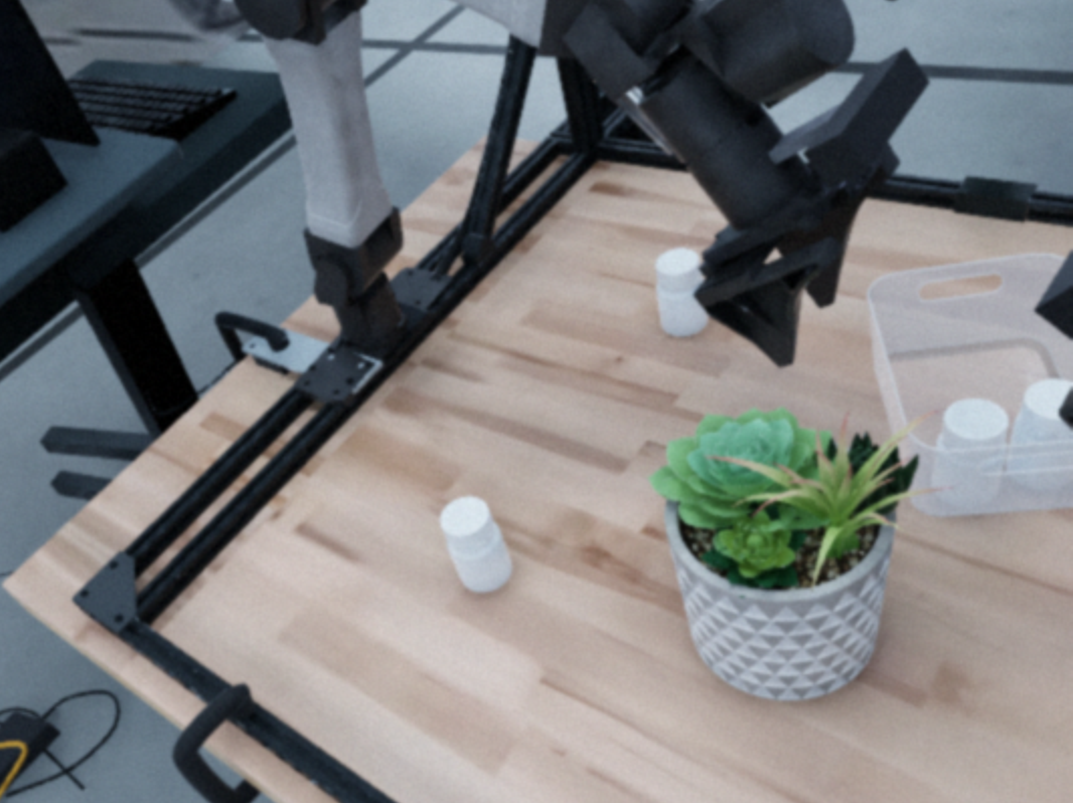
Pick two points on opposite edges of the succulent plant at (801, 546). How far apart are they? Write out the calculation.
Real span ≈ 17.5 cm
Edge pixels: (801, 429), (801, 699)
Span in pixels = 699 - 429 = 270 px
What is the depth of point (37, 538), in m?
2.126
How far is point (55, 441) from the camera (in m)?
2.102
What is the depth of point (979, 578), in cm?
64.8
